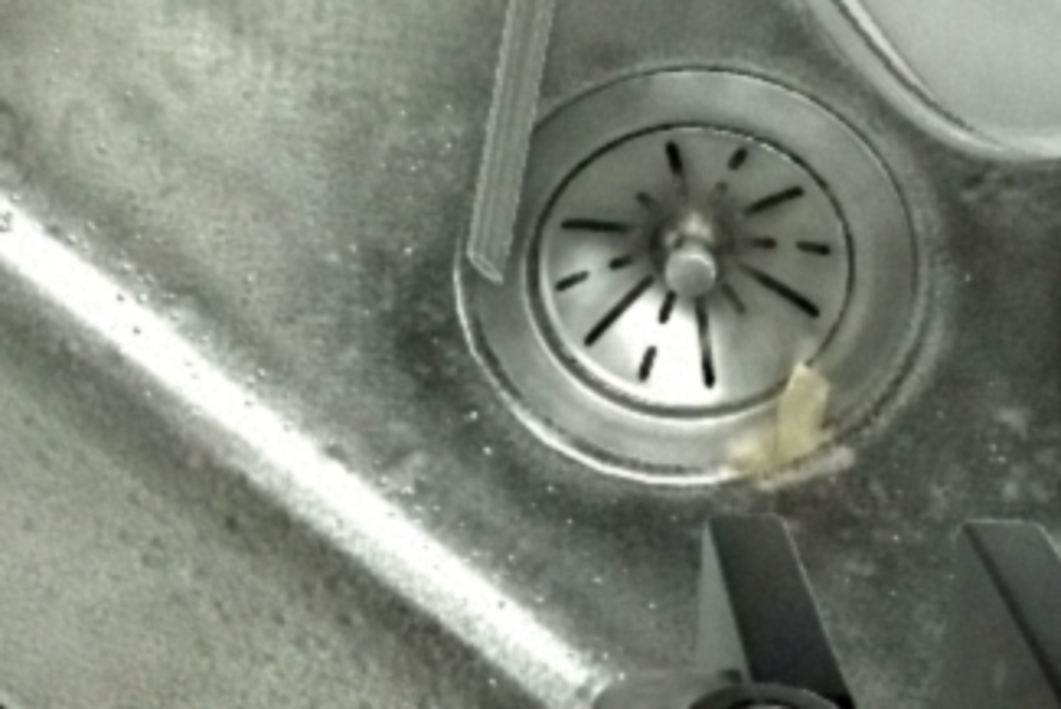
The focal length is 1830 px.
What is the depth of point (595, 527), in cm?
51.4
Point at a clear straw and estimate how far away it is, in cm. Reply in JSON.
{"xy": [501, 145], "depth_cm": 44.3}
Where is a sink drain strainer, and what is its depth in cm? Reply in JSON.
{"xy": [687, 259], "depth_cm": 47.3}
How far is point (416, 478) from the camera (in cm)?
51.1
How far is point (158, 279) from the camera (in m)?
0.485
